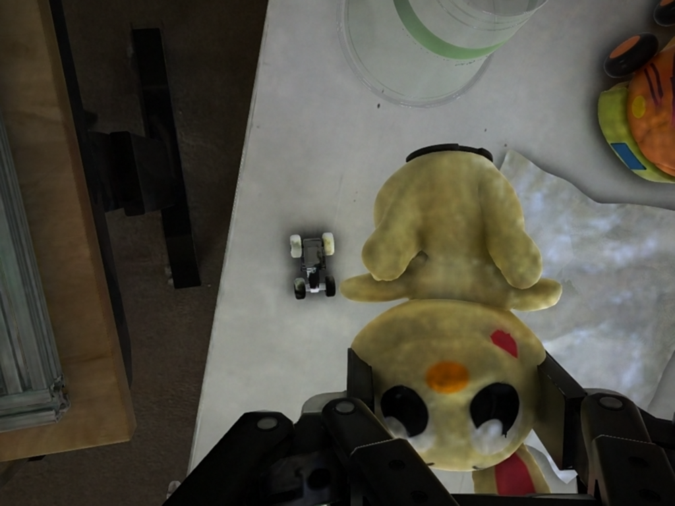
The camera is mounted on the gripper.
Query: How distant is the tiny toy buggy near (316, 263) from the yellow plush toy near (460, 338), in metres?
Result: around 0.162 metres
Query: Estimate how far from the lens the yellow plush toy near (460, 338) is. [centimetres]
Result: around 13.1 centimetres
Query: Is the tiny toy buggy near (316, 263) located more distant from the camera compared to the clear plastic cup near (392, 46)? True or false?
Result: true
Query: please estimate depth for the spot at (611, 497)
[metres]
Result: around 0.081 metres
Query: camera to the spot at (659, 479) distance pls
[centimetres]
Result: around 8.4 centimetres
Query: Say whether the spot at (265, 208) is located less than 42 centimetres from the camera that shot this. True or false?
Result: true
